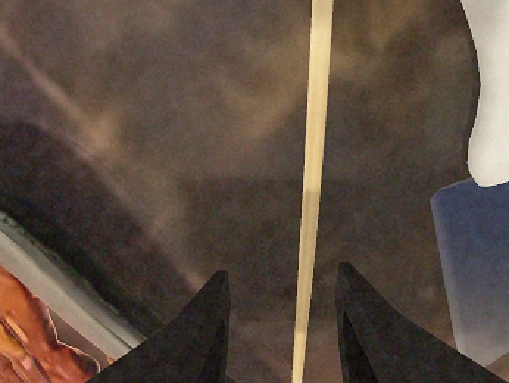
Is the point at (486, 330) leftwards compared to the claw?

No.

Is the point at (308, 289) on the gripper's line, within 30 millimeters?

Yes.

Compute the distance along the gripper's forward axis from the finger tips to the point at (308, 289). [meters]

Around 0.008 meters.

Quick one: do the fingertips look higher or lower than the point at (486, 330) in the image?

Higher.

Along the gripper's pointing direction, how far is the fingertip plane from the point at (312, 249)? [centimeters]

Around 0.6 centimeters.

